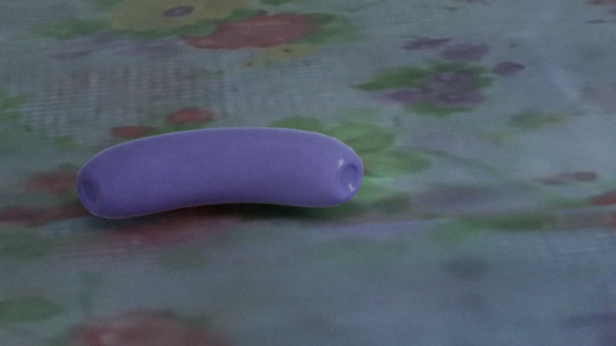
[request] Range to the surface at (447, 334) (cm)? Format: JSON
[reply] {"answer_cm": 46.4}
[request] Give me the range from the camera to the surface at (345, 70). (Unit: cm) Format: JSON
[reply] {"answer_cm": 64.3}
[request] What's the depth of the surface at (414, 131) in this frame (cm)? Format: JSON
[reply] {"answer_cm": 59.1}
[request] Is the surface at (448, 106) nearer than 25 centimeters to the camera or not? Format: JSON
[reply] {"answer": false}
